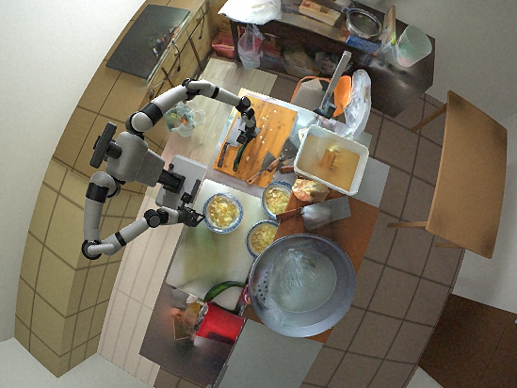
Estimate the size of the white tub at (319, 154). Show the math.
Actual size ≈ 29.8 cm
Opposite edges: (299, 146), (363, 173)
Size in pixels = √((363 - 299)² + (173 - 146)²) = 69 px
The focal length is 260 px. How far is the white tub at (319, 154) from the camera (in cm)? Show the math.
Distance from the camera = focal length · actual size / size in pixels = 260 · 29.8 / 69 = 112.3 cm
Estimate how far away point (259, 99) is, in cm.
150.3
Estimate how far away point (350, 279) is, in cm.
101.2
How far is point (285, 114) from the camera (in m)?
1.48
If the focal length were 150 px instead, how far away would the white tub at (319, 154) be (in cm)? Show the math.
Distance from the camera = focal length · actual size / size in pixels = 150 · 29.8 / 69 = 64.8 cm
